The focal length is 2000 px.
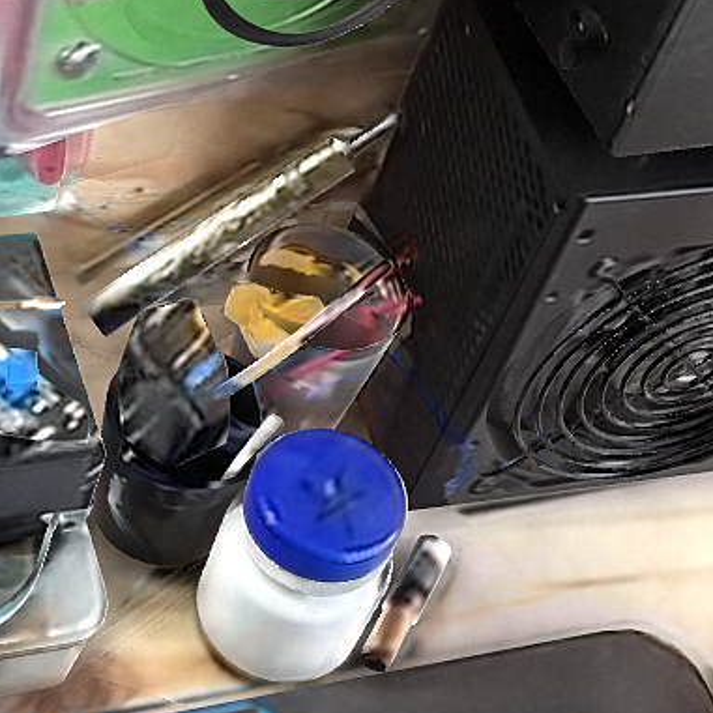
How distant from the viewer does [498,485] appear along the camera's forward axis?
63.1cm

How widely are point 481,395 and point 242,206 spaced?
9.0 cm

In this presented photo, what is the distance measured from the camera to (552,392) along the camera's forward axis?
622 mm

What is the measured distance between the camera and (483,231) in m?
0.556

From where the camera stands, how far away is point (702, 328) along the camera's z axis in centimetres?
58.5

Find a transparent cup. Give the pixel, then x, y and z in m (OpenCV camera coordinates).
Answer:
(347, 285), at (-0.003, -0.022, 0.622)

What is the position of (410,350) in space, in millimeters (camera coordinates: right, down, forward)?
(16, -2, 607)

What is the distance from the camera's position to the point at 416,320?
1.973ft

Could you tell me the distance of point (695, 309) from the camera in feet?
1.949

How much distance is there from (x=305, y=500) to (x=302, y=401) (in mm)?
67

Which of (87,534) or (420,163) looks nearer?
(87,534)

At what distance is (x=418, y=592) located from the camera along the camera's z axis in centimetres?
59.4

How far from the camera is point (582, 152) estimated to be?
1.717ft

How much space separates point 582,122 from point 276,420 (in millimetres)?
119

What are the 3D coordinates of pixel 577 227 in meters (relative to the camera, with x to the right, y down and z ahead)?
(0.058, -0.034, 0.526)

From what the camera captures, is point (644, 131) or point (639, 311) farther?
point (639, 311)

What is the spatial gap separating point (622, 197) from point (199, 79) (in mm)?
119

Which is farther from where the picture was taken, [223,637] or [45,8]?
[223,637]
